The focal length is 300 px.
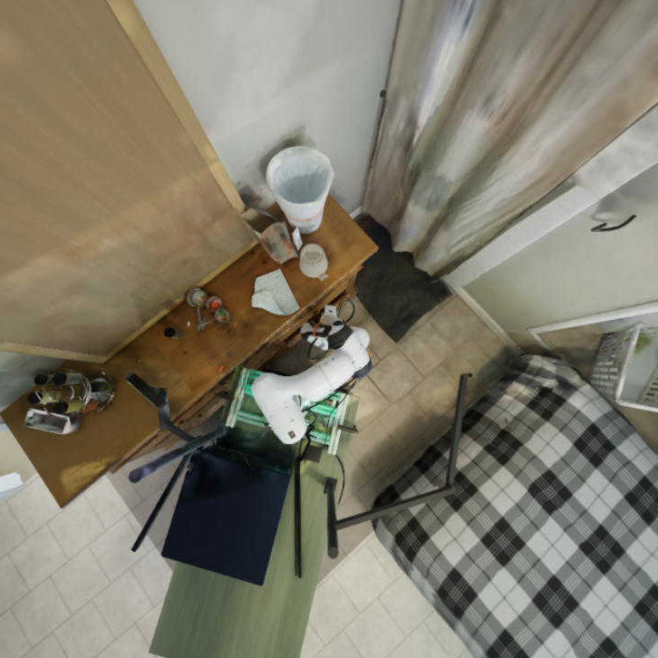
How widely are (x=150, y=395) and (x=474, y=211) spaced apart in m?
1.62

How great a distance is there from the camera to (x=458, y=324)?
2.23 metres

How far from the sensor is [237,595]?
128.2 cm

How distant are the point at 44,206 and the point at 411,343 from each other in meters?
2.02

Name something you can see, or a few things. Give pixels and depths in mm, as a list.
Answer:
- dark square slab (222, 528): 1151 mm
- laundry basket (622, 382): 1552 mm
- wire spice rack (102, 396): 1300 mm
- crumpled bag (282, 244): 1248 mm
- towel (277, 293): 1367 mm
- plastic measuring jug (310, 254): 1269 mm

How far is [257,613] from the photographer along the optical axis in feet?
4.18

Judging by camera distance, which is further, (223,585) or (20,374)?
(223,585)

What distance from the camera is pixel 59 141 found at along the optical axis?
637 millimetres

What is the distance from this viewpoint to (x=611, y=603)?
1290 mm

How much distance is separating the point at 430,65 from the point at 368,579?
2796 mm

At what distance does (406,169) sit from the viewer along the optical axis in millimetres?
1597

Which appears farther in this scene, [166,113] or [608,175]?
[608,175]

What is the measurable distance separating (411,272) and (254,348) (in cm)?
145.6

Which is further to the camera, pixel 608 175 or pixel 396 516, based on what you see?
pixel 396 516

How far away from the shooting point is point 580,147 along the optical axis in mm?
913

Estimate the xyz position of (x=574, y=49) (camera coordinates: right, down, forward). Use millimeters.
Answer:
(657, -748, 774)

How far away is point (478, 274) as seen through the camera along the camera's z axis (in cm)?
189.2

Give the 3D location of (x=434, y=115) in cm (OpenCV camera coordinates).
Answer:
(44.4, -89.5, 122.3)
